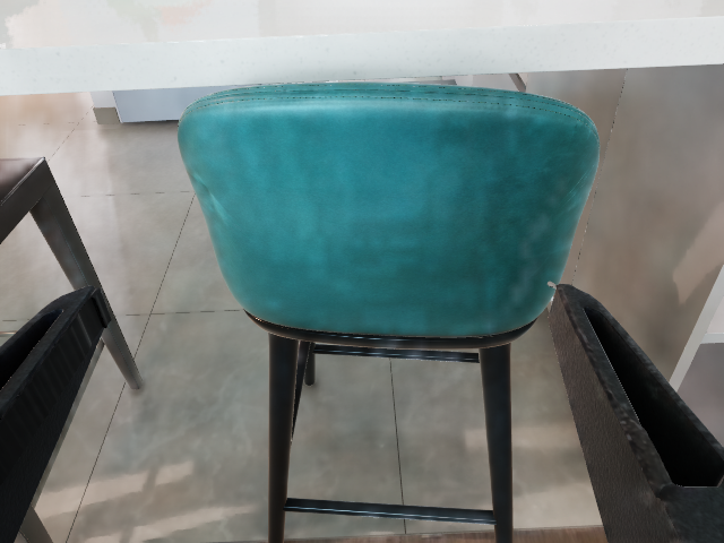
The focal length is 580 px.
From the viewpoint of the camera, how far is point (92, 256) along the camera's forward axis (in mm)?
1684

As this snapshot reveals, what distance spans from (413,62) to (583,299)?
1.411ft

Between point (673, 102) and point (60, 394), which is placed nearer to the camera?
point (60, 394)

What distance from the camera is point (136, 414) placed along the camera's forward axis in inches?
48.74

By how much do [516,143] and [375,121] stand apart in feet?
0.349

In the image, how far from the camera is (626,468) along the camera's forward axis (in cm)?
9.1

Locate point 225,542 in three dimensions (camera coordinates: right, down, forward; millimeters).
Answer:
(-240, 477, 1016)

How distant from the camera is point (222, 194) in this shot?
20.11 inches

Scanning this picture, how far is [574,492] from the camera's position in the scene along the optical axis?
1.065 m

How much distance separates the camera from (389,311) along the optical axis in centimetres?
58.6

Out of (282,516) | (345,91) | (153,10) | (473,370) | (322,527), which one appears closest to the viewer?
(345,91)

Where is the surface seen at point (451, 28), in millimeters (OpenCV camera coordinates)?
(76, -206, 490)

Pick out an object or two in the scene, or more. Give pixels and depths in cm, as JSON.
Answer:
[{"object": "teal bar stool", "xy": [354, 171], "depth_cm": 45.7}]

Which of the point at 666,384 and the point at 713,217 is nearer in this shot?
the point at 666,384

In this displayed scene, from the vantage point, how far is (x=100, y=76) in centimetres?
50.7

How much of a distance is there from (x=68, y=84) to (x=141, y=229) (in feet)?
4.399

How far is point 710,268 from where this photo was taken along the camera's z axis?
0.682m

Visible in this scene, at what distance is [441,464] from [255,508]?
36.1 centimetres
